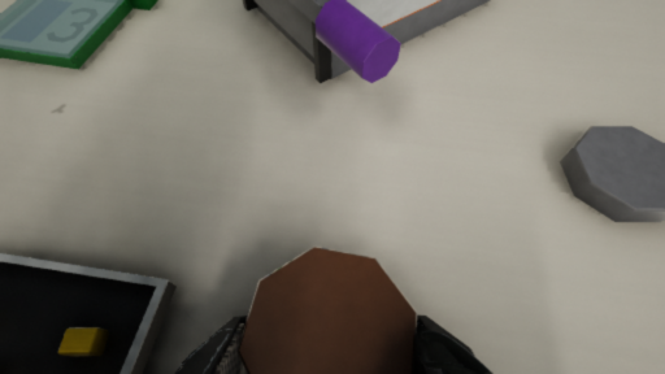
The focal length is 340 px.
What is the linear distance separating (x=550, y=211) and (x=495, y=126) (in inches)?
1.95

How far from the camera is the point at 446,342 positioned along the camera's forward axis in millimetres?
76

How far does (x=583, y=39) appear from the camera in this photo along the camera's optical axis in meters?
0.207

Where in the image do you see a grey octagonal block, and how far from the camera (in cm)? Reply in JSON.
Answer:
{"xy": [599, 170], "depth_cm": 14.2}

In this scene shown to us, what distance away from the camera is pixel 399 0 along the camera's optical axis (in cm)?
17.6

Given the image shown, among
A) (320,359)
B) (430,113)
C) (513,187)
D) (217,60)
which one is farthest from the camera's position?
(217,60)

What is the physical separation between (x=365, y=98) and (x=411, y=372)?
0.449ft

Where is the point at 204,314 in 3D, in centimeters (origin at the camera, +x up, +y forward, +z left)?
(-4.7, 12.5, 4.7)

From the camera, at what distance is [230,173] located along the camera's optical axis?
0.517 ft

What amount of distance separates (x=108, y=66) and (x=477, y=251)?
0.726ft

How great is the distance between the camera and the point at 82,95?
0.185m

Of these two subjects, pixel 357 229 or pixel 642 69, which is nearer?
pixel 357 229

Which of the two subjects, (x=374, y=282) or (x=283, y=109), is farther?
(x=283, y=109)

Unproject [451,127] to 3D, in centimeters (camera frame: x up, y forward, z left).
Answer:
(3.0, 17.1, -6.0)

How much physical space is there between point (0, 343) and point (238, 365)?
95 millimetres

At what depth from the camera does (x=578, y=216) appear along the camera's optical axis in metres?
0.145

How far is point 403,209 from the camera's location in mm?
147

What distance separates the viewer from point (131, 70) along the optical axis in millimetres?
195
